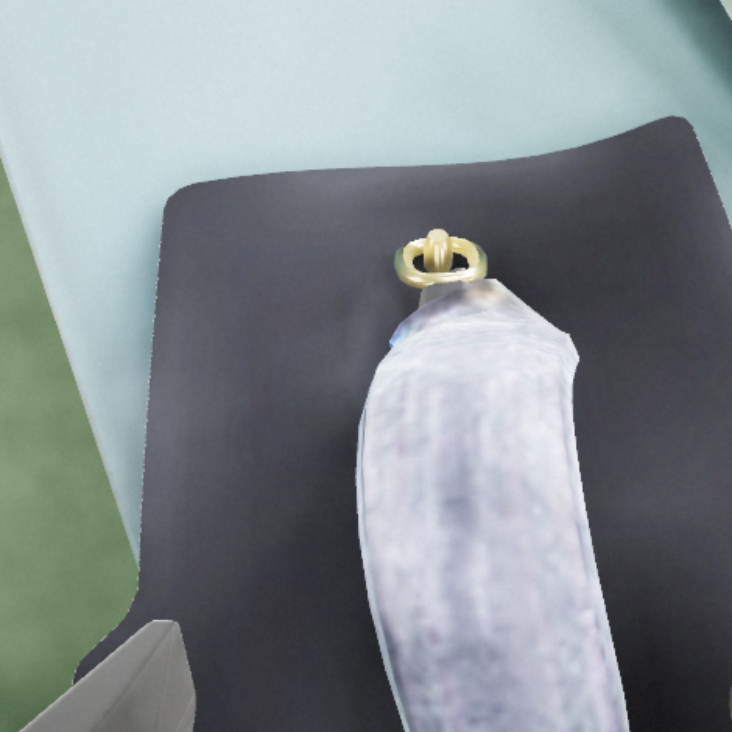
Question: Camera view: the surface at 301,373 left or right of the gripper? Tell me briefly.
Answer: Confirmed: left.

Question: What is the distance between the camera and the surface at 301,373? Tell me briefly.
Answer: 19.1 cm or so.

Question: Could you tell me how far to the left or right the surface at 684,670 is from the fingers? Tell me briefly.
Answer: Around 3.7 cm to the right.

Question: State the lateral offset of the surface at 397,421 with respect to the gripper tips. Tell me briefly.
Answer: Maybe 0.8 cm to the left.

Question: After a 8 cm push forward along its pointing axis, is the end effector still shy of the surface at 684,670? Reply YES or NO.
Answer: NO.

